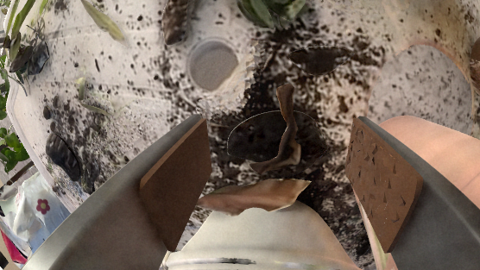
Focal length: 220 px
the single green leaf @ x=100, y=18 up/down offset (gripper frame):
Up: 0.093 meters.
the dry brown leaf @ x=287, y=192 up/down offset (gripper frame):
Down: 0.076 meters.
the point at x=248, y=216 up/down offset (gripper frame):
Down: 0.077 meters.
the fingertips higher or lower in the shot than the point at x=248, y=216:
Higher.
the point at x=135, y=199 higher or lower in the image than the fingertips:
Lower.
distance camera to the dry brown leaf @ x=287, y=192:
0.186 meters.
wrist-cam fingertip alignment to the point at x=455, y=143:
Right: 0.103 meters / up: 0.000 meters.
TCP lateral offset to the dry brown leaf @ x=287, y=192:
Right: 0.010 meters.
